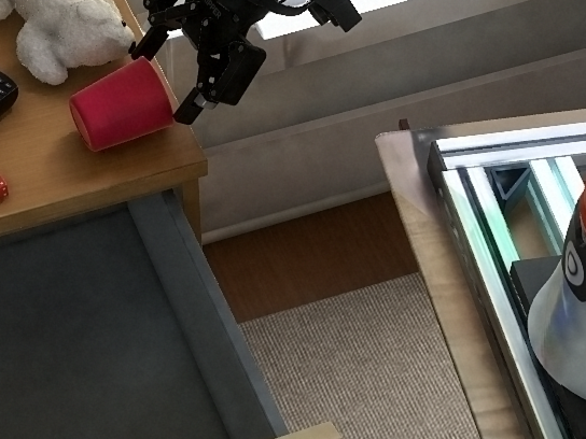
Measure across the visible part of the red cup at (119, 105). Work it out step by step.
True span ≈ 6.5 cm
Opposite edges: (106, 75), (133, 138)
Apparent span = √((133 - 106)² + (138 - 75)²) = 69 px
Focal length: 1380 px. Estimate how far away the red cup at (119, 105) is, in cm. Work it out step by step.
Distance = focal length × true span / apparent span = 1380 × 6.5 / 69 = 130.0 cm
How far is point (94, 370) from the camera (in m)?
1.42
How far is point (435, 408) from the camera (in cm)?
198.1
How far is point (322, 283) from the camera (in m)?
2.16
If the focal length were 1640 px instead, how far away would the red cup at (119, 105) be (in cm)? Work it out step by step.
Distance = focal length × true span / apparent span = 1640 × 6.5 / 69 = 154.5 cm
